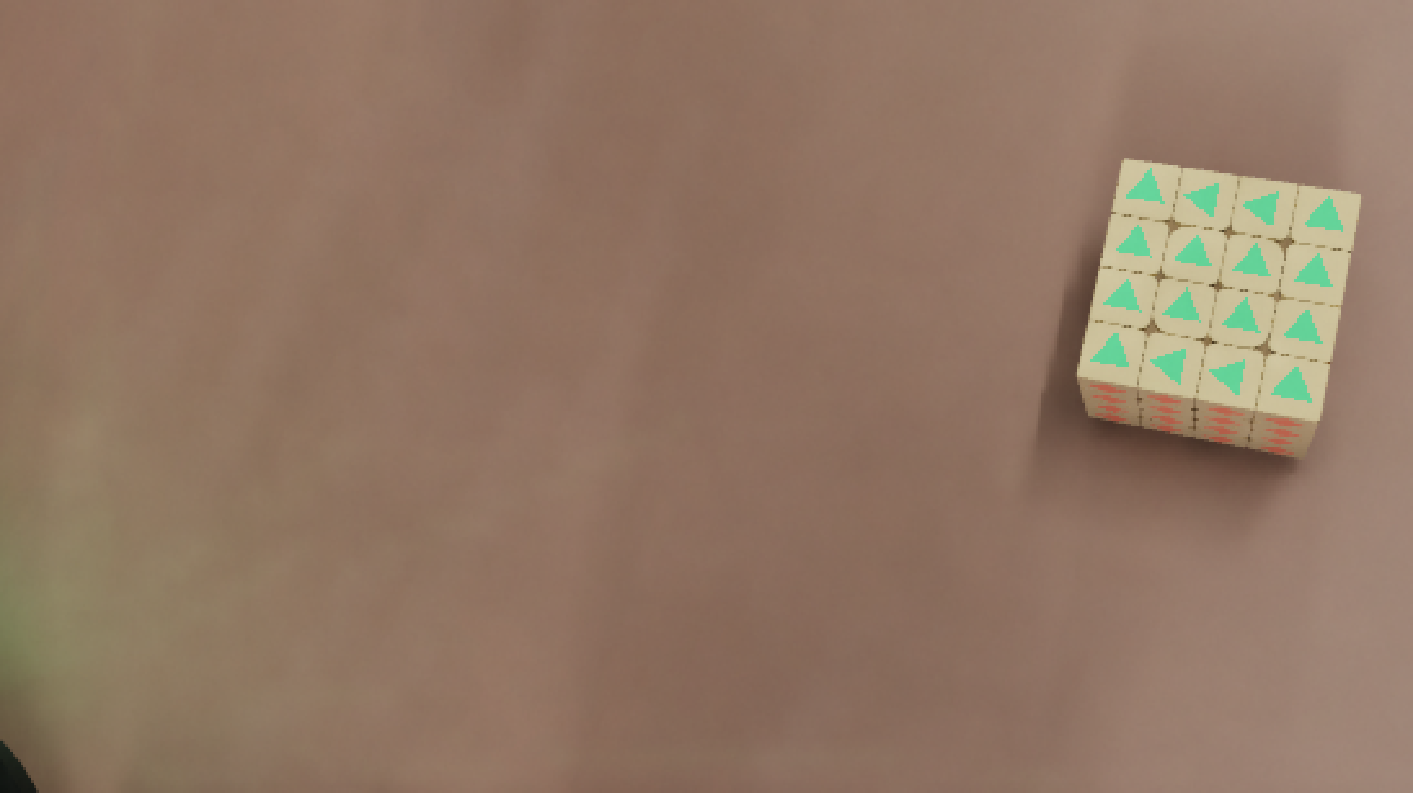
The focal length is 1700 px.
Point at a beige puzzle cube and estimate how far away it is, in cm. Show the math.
Pixel: (1179, 298)
Endpoints: (1098, 280), (1338, 328)
Size in pixels = √((1338 - 1098)² + (328 - 280)²) = 245 px
True size ≈ 6.0 cm
Distance from the camera = focal length × true size / size in pixels = 1700 × 6.0 / 245 = 41.6 cm
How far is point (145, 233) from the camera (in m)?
0.59
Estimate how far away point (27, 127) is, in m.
0.62
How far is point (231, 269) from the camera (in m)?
0.58
